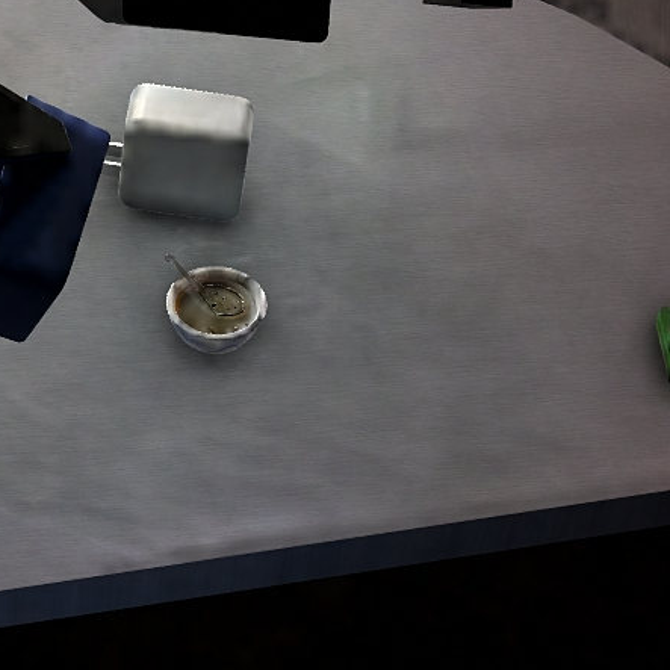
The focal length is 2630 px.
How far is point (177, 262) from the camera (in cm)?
116.4
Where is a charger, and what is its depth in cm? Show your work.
Pixel: (201, 159)
Edge pixels: (168, 213), (185, 89)
Apparent size = √((185 − 168)² + (213 − 89)²) = 125 px
True size ≈ 5.8 cm
Depth = focal length × true size ÷ apparent size = 2630 × 5.8 ÷ 125 = 122.0 cm
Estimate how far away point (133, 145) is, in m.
1.15
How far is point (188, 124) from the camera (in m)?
1.15
